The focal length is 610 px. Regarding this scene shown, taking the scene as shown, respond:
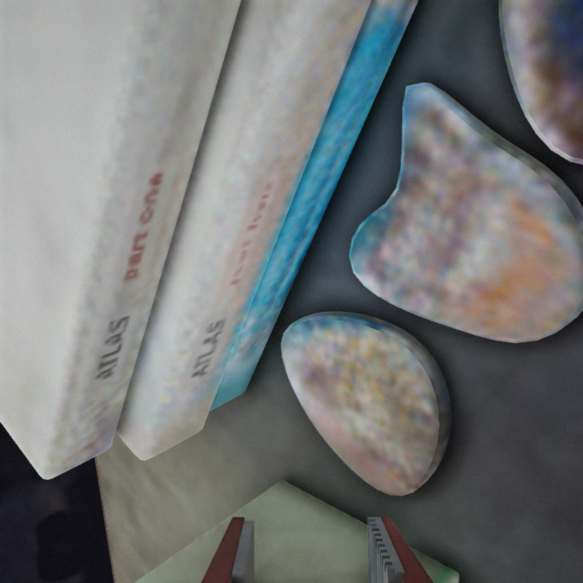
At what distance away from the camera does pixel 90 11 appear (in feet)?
0.417

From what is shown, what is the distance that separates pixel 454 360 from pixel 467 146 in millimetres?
63

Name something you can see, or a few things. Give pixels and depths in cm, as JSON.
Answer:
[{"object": "mottled beige disc", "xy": [343, 365], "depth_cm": 20.1}, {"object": "notched mottled slab", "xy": [493, 209], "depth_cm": 15.7}]

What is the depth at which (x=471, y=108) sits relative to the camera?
6.33 inches

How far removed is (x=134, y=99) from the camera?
0.421ft

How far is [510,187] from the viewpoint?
15.3cm

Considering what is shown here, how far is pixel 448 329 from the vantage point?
0.180 m

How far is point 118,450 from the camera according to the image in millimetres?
321

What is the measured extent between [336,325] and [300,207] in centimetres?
4.1

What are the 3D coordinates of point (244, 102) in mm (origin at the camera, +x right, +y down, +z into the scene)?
(-11, -44, 141)

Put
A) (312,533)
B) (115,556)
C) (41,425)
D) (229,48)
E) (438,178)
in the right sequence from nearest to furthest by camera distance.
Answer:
(229,48), (438,178), (41,425), (312,533), (115,556)

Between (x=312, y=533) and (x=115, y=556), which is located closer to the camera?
(x=312, y=533)

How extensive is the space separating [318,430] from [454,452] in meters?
0.049

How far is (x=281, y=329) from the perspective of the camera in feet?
0.735

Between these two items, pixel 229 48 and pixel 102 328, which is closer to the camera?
pixel 229 48

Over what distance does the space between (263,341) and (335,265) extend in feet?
0.140

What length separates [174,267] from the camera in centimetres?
17.2

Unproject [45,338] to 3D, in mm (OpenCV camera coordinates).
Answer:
(-70, 13, 175)
